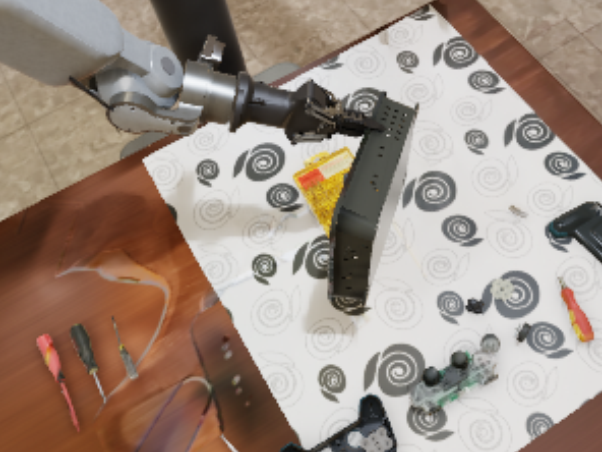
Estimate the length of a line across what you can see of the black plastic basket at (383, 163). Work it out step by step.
Real size ≈ 27.5 cm
Edges: (337, 297), (399, 101)
Size in pixels = √((399 - 337)² + (297 - 101)²) = 206 px
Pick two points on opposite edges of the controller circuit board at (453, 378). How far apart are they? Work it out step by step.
Real size ≈ 12.7 cm
Edges: (413, 401), (492, 356)
Size in pixels = √((492 - 413)² + (401 - 356)²) = 91 px
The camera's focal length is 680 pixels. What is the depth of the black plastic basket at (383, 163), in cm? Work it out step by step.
Depth = focal length × real size / size in pixels = 680 × 27.5 / 206 = 90.8 cm
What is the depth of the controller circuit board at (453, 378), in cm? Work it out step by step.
Depth = focal length × real size / size in pixels = 680 × 12.7 / 91 = 94.9 cm
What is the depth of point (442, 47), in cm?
123.3
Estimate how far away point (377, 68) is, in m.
1.221
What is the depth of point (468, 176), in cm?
110.1
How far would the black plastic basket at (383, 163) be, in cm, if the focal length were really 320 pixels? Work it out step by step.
Depth = focal length × real size / size in pixels = 320 × 27.5 / 206 = 42.7 cm
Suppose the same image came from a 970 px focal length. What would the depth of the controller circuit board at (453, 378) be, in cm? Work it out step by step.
Depth = focal length × real size / size in pixels = 970 × 12.7 / 91 = 135.4 cm
